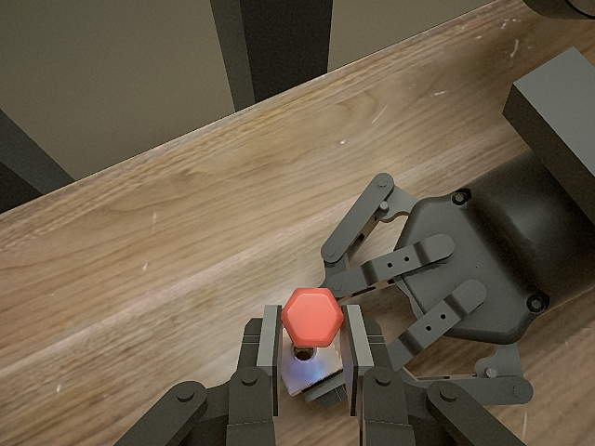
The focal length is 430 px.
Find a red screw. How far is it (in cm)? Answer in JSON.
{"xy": [314, 308], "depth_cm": 16.5}
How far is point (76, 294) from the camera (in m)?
0.286
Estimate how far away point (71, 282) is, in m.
0.289
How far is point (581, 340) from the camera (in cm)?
27.3
